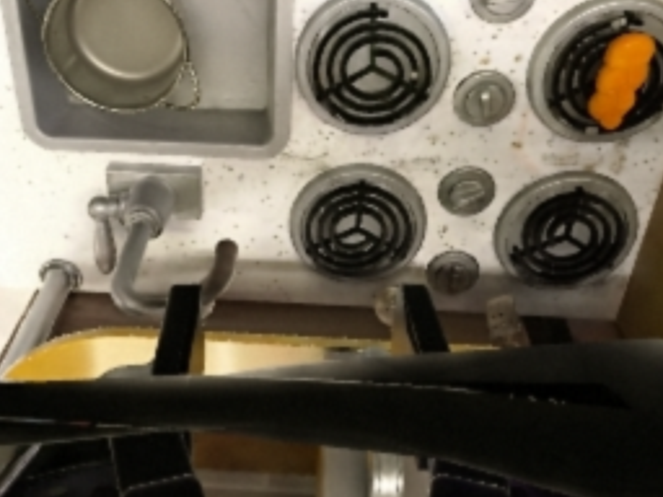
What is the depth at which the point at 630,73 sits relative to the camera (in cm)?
62.1

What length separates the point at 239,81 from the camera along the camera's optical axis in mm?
731

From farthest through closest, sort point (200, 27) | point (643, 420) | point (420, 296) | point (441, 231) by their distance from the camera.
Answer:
1. point (441, 231)
2. point (200, 27)
3. point (420, 296)
4. point (643, 420)

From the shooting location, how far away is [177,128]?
28.06 inches

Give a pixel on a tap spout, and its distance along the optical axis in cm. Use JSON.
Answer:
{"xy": [135, 304], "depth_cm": 56.2}

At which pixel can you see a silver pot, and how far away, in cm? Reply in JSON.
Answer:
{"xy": [102, 32], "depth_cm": 69.9}

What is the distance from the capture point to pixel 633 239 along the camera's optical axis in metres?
0.745

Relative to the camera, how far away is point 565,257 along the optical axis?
0.757 metres

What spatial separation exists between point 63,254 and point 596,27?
0.552 m

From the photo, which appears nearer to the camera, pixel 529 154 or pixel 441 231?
pixel 529 154

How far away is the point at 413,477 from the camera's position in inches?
16.91

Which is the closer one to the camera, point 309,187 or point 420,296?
point 420,296

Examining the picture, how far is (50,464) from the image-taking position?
12.4 cm

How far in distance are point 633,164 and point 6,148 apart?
592 millimetres

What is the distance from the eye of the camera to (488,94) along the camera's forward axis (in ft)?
2.136

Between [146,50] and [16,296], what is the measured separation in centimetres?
97.6

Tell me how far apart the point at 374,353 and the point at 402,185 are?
278 mm

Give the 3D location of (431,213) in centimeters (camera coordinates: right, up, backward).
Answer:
(9.6, 3.5, -74.1)

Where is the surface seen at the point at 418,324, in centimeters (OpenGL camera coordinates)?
(1.8, -1.6, -15.9)
